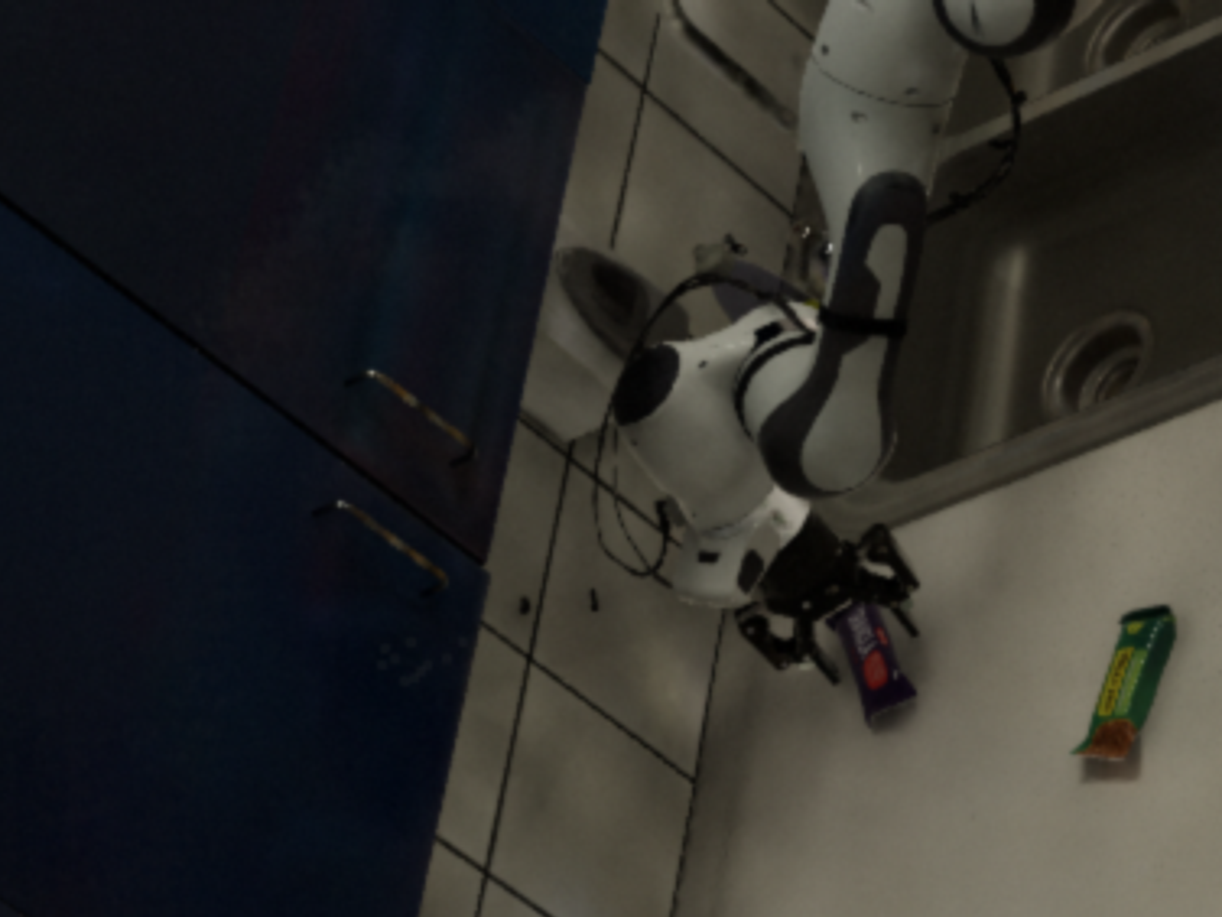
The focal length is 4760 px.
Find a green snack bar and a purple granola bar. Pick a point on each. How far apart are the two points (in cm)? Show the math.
Green snack bar: pixel (1145, 668), depth ≈ 355.5 cm
Purple granola bar: pixel (862, 622), depth ≈ 382.4 cm
Gap in the image plane ≈ 20.1 cm
Depth gap = 382.4 − 355.5 = 26.9 cm
Distance = √(gap in the image plane² + depth gap²) = √(20.1² + 26.9²) = 33.6 cm
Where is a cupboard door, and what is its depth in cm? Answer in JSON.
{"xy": [95, 515], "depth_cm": 293.0}
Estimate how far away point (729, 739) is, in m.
3.896
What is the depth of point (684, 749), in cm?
389.5
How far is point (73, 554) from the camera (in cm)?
290.6
